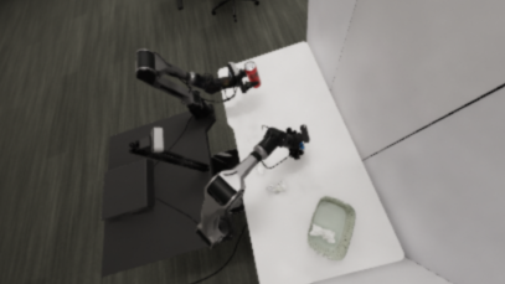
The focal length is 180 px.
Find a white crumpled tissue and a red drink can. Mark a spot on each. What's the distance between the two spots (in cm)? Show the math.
White crumpled tissue: at (317, 232), depth ~ 77.8 cm
Red drink can: at (251, 68), depth ~ 83.2 cm
Offset across the image ~ 76.3 cm
Depth offset = 83.2 - 77.8 = 5.4 cm
Total distance = sqrt(offset across the image**2 + depth offset**2) = sqrt(76.3**2 + 5.4**2) = 76.5 cm
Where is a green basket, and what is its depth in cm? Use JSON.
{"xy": [339, 222], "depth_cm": 79.2}
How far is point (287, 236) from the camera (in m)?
0.808
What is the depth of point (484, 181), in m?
0.339
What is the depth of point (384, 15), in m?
0.452
